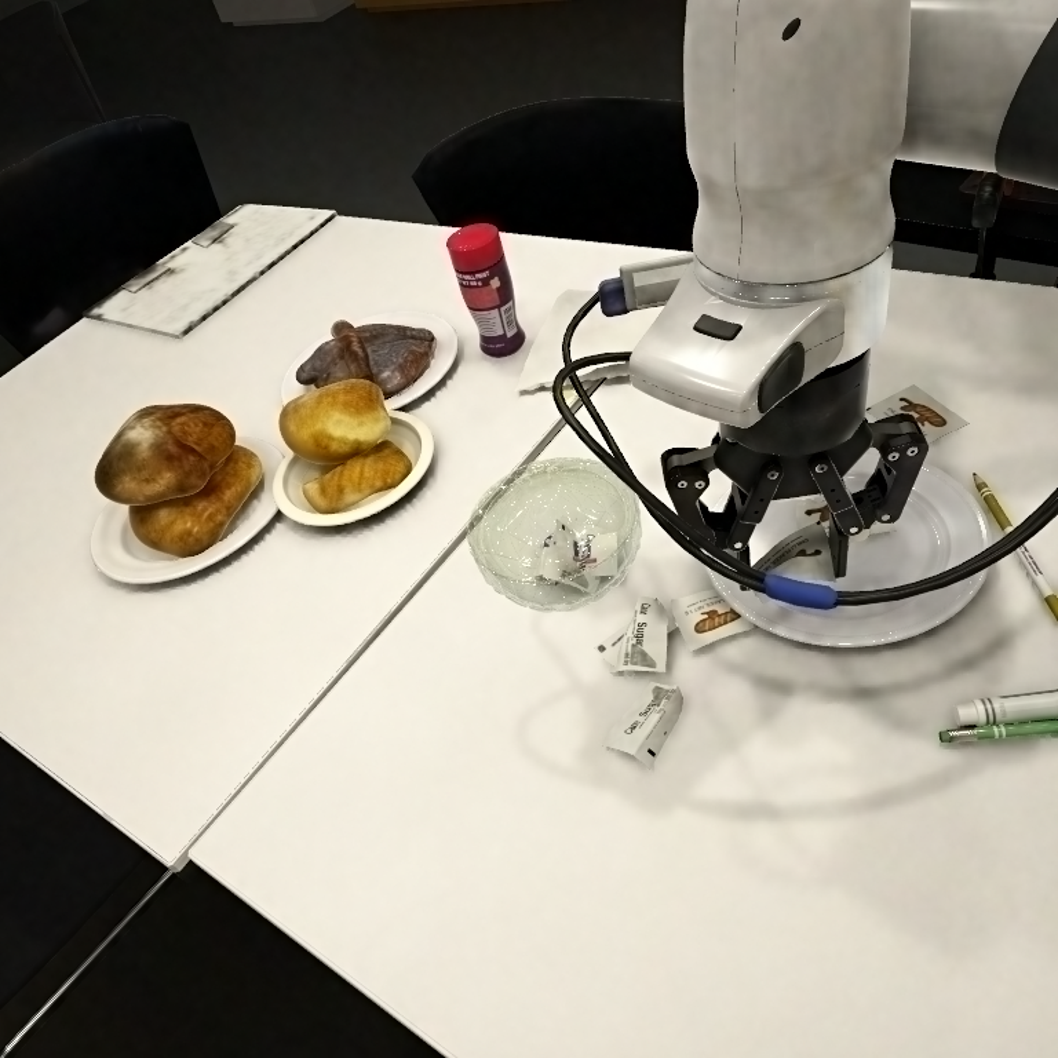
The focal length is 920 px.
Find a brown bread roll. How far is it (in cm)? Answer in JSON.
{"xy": [177, 436], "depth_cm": 78.9}
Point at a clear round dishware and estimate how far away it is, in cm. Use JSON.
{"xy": [532, 542], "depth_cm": 61.7}
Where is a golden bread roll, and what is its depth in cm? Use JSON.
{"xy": [360, 418], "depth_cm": 78.3}
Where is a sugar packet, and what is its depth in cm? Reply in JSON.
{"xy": [646, 649], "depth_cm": 60.7}
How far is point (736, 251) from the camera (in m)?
0.392
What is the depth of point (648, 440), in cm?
77.5
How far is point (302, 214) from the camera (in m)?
1.270
